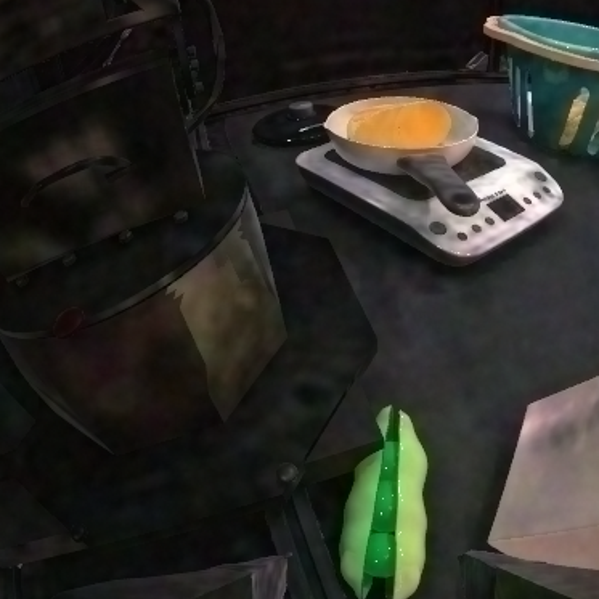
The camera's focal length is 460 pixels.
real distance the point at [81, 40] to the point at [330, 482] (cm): 20.4
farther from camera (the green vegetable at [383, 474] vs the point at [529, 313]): point at [529, 313]
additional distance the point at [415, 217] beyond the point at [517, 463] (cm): 12.2
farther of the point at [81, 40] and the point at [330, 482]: point at [330, 482]
